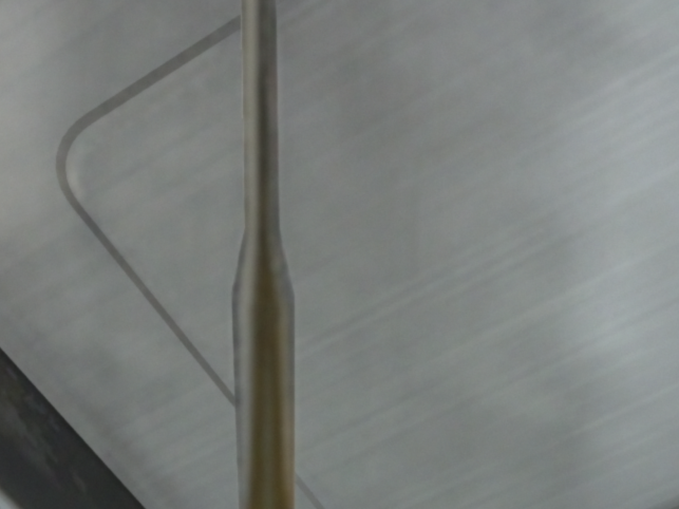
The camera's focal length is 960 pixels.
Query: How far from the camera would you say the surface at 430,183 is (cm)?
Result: 13.7cm
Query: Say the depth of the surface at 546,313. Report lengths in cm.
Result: 14.9cm
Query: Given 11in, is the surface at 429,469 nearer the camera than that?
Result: yep
